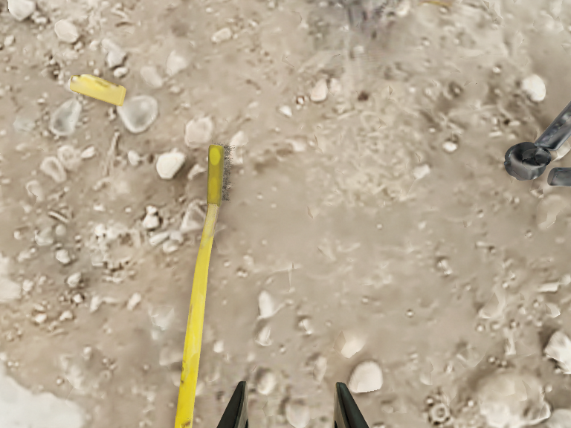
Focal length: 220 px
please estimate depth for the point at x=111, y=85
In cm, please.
19.0cm.
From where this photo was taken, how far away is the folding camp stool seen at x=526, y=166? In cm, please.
19.1cm.
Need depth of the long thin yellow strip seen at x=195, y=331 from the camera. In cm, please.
17.1cm.
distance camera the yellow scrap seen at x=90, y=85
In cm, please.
18.9cm.
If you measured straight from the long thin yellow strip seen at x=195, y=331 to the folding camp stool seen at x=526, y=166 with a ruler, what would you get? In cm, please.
30.5cm.
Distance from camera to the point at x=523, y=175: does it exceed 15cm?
Yes.
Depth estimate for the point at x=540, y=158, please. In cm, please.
19.0cm.
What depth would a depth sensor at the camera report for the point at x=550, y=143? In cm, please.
18.0cm.
